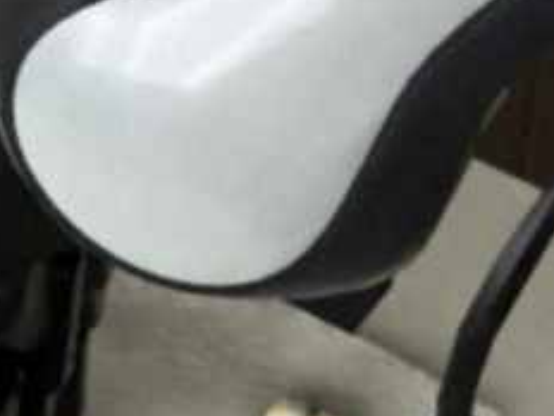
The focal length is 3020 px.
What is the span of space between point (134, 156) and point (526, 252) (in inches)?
2.86

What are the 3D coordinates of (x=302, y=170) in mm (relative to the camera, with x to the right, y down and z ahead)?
(4, -7, 534)

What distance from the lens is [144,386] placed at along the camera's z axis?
2.943ft

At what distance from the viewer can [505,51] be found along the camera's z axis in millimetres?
511

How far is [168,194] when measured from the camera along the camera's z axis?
0.543 metres

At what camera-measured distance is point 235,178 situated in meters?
0.537

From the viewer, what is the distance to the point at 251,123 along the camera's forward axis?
1.736ft

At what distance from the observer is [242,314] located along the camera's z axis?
0.917 meters

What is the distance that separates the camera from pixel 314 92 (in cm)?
52.4

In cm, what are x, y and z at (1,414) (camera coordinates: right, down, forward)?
(-6.7, 5.0, 73.7)

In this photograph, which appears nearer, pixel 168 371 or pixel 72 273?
pixel 72 273

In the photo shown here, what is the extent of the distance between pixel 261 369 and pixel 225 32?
0.391 meters

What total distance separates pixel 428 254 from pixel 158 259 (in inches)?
15.41

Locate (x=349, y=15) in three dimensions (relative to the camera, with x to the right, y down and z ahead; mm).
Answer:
(12, -33, 515)

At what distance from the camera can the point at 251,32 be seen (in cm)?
52.1

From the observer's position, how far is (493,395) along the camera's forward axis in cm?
90.9

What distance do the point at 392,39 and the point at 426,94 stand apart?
12mm

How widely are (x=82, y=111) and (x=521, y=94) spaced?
1.209 m
